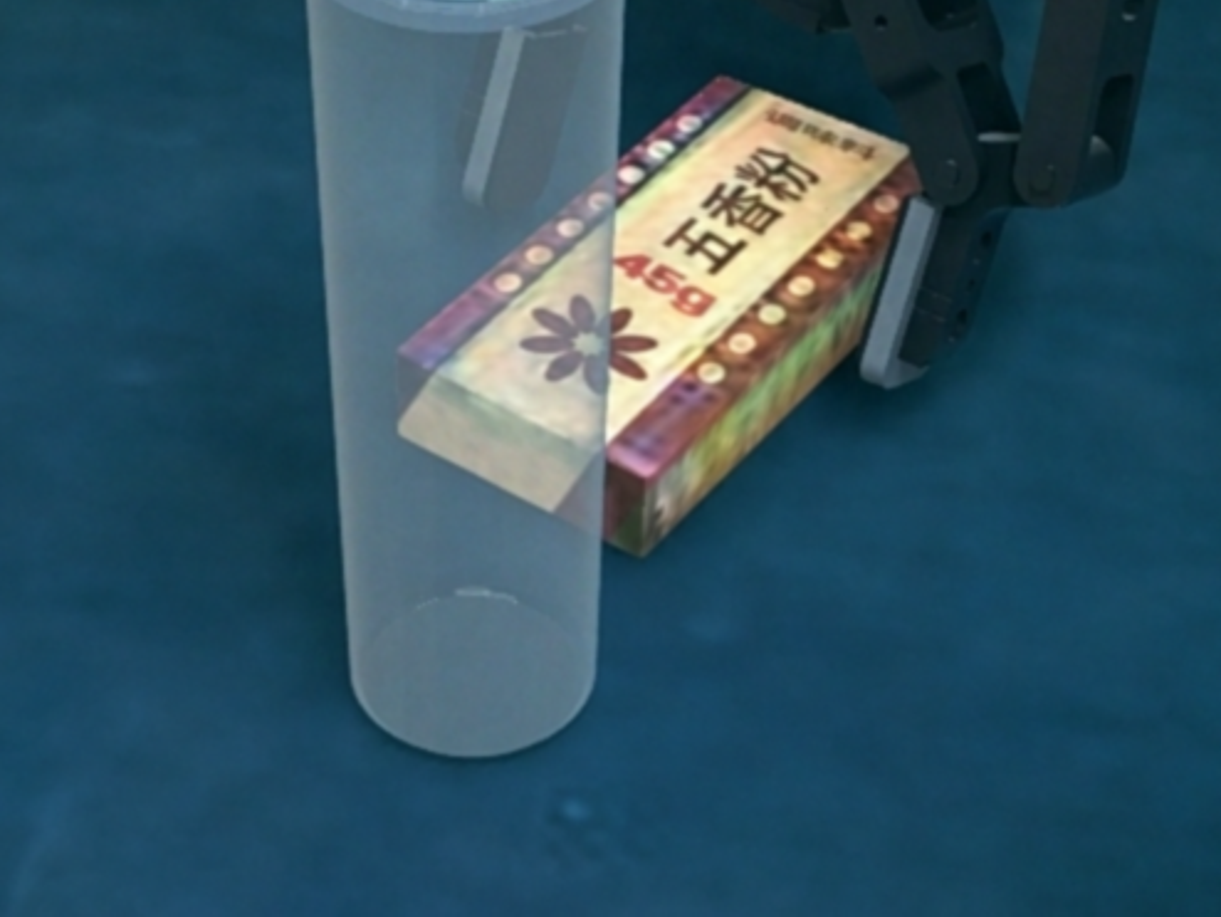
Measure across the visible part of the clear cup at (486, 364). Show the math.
True span ≈ 4.5 cm
Edges: (331, 364), (608, 364)
Span in the image = 608 − 331 = 277 px
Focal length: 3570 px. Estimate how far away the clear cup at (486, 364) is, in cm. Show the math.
Depth = focal length × true span / span in the image = 3570 × 4.5 / 277 = 58.0 cm
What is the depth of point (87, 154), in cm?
75.8
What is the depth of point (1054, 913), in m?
0.600
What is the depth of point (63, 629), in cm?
64.9
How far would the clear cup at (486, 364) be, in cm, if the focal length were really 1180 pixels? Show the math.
Depth = focal length × true span / span in the image = 1180 × 4.5 / 277 = 19.2 cm
